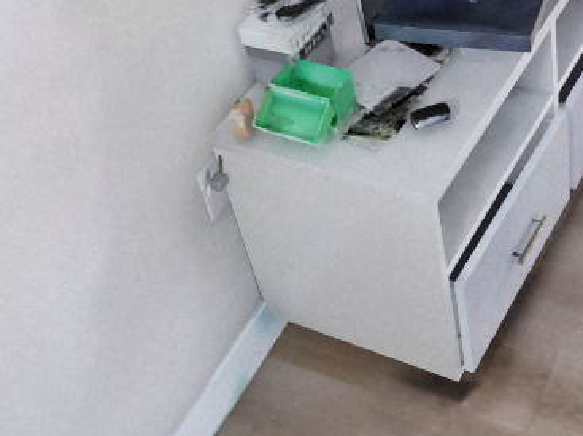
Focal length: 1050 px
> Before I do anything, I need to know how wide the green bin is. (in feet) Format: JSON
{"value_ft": 0.5}
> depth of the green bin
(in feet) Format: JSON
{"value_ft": 6.1}
